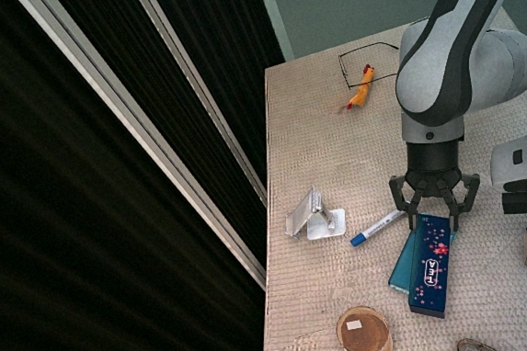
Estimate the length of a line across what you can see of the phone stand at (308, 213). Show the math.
True size ≈ 11.9 cm
Edges: (286, 213), (344, 213)
Apparent size = 344 - 286 = 58 px
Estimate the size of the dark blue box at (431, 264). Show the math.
True size ≈ 17.3 cm
Edges: (426, 315), (436, 216)
Apparent size = sqrt((436 - 426)^2 + (315 - 216)^2) = 100 px
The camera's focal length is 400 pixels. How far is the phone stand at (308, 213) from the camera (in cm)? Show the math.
Distance = focal length * true size / apparent size = 400 * 11.9 / 58 = 82.1 cm
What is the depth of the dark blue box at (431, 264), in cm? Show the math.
Distance = focal length * true size / apparent size = 400 * 17.3 / 100 = 69.2 cm
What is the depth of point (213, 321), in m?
0.669
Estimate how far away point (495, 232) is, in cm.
68.5
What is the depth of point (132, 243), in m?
0.500
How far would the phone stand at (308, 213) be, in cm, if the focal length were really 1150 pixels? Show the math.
Distance = focal length * true size / apparent size = 1150 * 11.9 / 58 = 235.9 cm
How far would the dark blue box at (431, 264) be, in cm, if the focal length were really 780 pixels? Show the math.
Distance = focal length * true size / apparent size = 780 * 17.3 / 100 = 134.9 cm
